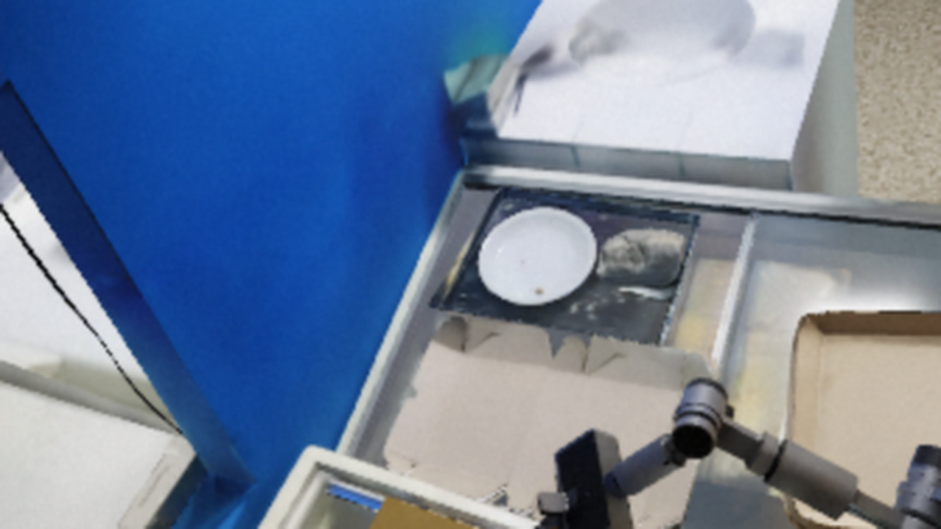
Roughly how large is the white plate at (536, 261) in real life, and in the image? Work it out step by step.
Physical size ~ 21.3 cm
Edge pixels: (478, 256), (595, 256)
Apparent size = 595 - 478 = 117 px
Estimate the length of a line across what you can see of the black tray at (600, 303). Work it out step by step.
Physical size ~ 40.4 cm
Edge pixels: (465, 244), (682, 280)
Apparent size = sqrt((682 - 465)**2 + (280 - 244)**2) = 220 px
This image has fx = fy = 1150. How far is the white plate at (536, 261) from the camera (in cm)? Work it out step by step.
Depth = focal length * physical size / apparent size = 1150 * 21.3 / 117 = 209.4 cm
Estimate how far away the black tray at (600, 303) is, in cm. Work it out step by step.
Depth = focal length * physical size / apparent size = 1150 * 40.4 / 220 = 211.2 cm
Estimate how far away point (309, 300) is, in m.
1.866
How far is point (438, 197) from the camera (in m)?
2.216
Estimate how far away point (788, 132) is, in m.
2.035
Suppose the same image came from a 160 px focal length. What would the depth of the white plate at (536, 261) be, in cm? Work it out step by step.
Depth = focal length * physical size / apparent size = 160 * 21.3 / 117 = 29.1 cm
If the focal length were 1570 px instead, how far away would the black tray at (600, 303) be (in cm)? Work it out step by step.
Depth = focal length * physical size / apparent size = 1570 * 40.4 / 220 = 288.3 cm
